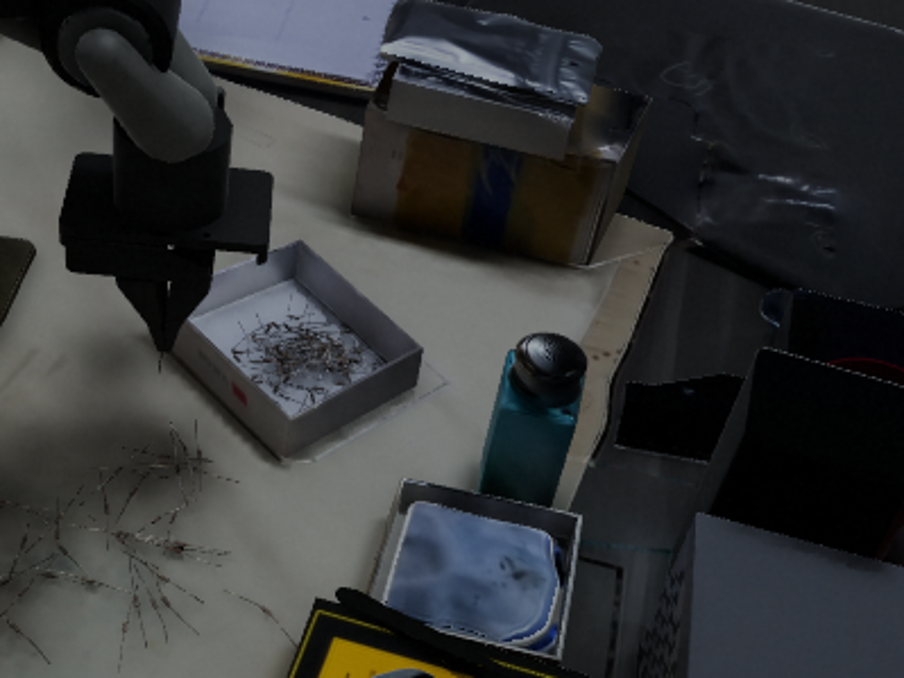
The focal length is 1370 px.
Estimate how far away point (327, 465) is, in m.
0.802
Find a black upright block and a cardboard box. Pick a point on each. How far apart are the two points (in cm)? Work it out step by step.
Black upright block: pixel (832, 425), depth ≈ 67.5 cm
Cardboard box: pixel (393, 193), depth ≈ 97.0 cm
Offset across the image ≈ 28.0 cm
Depth offset = 97.0 - 67.5 = 29.5 cm
Total distance = √(offset across the image² + depth offset²) = √(28.0² + 29.5²) = 40.7 cm
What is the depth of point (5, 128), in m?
0.992
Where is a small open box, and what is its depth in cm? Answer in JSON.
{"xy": [544, 522], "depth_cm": 76.8}
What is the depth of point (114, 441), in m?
0.786
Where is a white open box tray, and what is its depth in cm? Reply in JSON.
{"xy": [227, 377], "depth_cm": 81.0}
